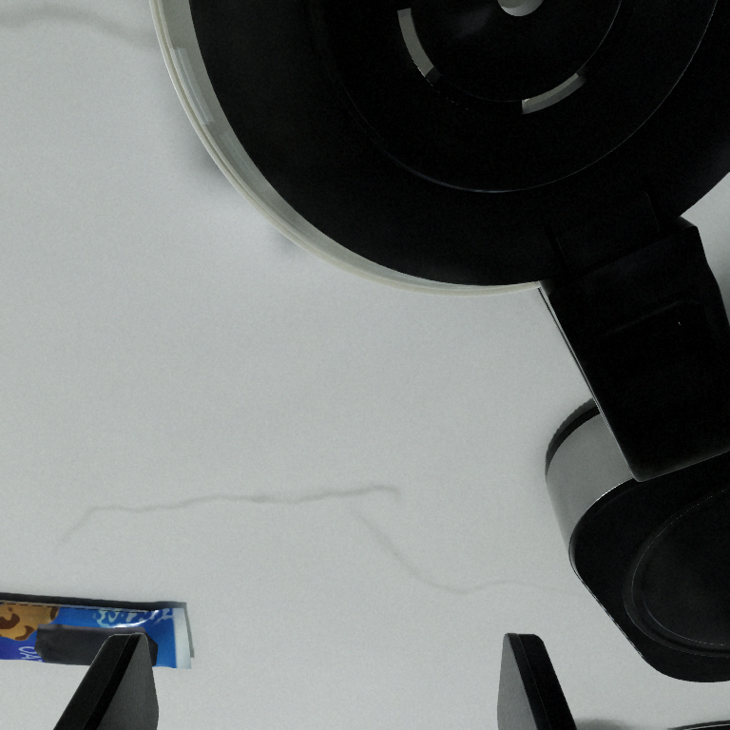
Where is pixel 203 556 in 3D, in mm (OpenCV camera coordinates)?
(-78, 92, 299)

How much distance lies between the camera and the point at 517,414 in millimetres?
251

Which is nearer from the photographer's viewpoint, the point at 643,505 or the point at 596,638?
the point at 643,505

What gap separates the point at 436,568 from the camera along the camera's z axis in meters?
0.304

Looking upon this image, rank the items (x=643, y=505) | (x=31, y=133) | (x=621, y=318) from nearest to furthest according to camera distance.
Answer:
(x=621, y=318) → (x=31, y=133) → (x=643, y=505)

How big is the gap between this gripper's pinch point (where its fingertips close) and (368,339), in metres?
0.130

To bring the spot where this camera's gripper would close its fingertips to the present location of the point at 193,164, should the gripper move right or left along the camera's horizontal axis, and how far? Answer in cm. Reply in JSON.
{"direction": "left", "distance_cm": 4.7}

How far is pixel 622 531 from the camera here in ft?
0.720

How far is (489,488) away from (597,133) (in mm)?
198

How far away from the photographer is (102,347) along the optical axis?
23.4 centimetres

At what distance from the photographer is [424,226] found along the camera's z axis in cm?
11.0

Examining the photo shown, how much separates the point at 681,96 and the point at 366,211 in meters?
0.053

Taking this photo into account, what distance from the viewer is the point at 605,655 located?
0.344 m

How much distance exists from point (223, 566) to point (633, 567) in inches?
7.29

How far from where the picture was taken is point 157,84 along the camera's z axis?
0.601ft

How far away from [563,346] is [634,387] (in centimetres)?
11.4

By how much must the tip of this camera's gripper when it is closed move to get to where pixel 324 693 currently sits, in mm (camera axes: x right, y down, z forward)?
(-17, 139, 248)

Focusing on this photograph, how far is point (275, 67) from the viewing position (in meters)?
0.096

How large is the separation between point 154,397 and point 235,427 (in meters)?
0.034

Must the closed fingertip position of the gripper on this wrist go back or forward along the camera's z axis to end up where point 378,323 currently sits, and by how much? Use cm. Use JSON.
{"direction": "forward", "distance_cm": 10.9}

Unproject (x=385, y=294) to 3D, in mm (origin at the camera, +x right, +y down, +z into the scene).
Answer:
(7, -25, 221)

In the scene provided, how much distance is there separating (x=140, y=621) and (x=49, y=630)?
0.149ft

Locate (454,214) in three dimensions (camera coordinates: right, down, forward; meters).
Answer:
(0.016, -0.027, 0.109)

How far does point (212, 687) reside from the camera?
0.363 meters

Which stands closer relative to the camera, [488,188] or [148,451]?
[488,188]

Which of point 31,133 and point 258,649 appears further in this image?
point 258,649

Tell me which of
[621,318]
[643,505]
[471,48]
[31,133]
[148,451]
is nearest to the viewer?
[471,48]
